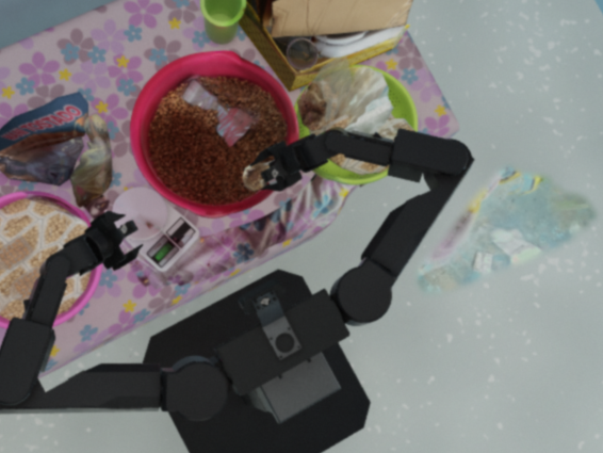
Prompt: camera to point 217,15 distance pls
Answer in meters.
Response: ~2.41 m

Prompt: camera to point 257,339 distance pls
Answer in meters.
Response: ~1.77 m

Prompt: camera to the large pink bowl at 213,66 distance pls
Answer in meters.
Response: ~2.23 m

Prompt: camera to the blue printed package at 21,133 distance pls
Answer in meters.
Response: ~2.25 m

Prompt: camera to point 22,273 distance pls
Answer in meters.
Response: ~2.12 m

